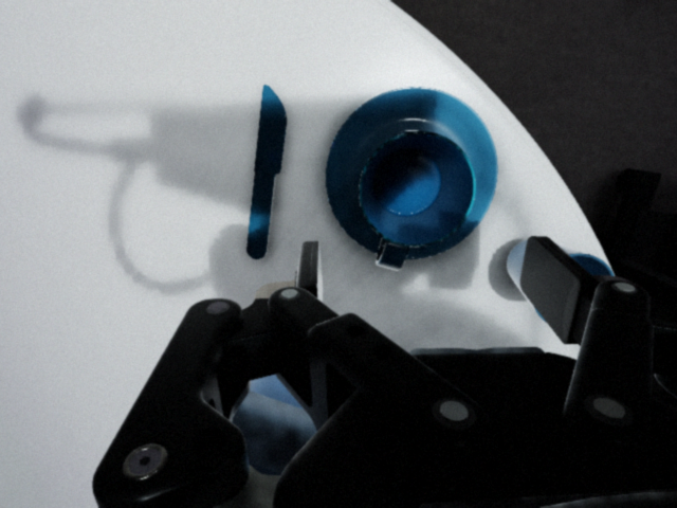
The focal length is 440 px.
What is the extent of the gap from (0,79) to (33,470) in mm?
282

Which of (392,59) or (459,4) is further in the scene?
(459,4)

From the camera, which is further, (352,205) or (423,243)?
(352,205)

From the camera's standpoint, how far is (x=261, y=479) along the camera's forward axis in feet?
0.250

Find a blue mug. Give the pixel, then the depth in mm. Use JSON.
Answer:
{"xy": [432, 169], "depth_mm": 256}

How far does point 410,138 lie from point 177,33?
0.475ft

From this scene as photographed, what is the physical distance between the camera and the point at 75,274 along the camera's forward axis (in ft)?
0.933

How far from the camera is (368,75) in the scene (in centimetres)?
24.9

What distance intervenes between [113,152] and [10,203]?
0.079 meters

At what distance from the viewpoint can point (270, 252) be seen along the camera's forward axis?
0.911 feet

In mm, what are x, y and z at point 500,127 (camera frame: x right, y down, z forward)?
(93, -72, 255)

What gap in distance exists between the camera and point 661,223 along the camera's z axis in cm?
122.9

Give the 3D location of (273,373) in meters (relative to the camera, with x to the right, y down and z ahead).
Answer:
(-0.018, 0.032, 0.119)

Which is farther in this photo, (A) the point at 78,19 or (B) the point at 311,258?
(A) the point at 78,19

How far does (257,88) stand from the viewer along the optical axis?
0.825 ft

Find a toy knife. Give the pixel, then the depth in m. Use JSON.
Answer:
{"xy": [269, 148], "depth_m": 0.258}

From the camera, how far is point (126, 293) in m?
0.287

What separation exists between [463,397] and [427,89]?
0.665 feet

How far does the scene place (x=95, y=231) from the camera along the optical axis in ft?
0.906
